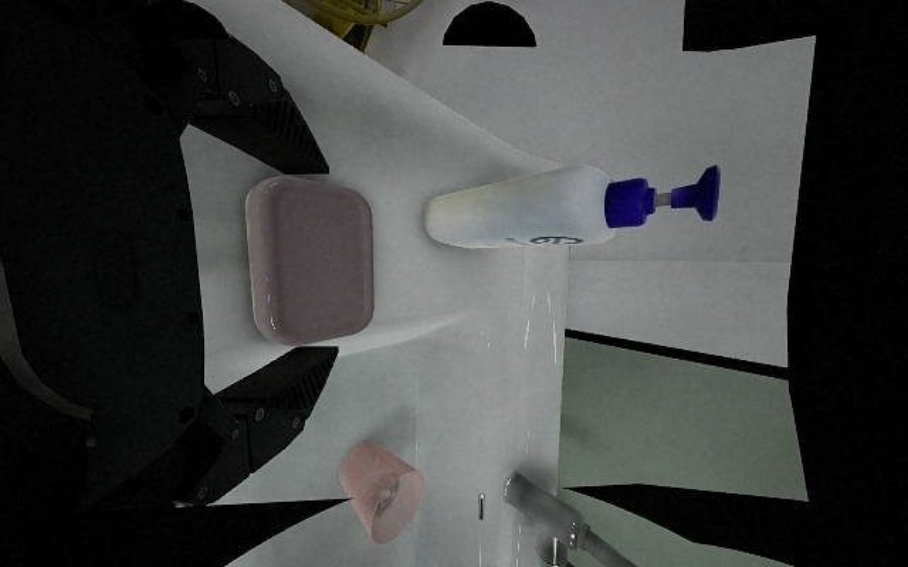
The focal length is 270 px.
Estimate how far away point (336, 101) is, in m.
0.19
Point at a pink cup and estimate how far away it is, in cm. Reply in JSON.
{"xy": [380, 474], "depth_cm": 31.9}
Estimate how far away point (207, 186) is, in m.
0.15
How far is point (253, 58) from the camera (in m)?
0.10
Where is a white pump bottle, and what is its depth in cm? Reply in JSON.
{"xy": [555, 193], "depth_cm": 17.3}
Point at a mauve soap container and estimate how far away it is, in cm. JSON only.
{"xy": [328, 260], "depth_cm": 16.8}
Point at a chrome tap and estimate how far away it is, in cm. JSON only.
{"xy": [555, 520], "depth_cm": 36.3}
